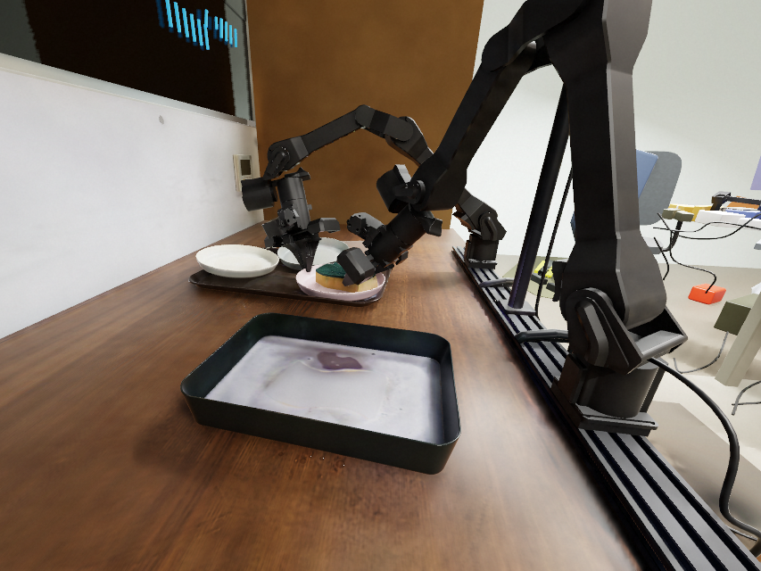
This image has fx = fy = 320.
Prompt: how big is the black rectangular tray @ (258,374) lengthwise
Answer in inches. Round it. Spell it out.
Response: eleven inches

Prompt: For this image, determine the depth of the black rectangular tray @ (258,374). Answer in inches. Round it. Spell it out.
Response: fifteen inches

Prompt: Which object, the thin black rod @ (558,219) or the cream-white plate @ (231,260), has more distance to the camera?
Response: the cream-white plate

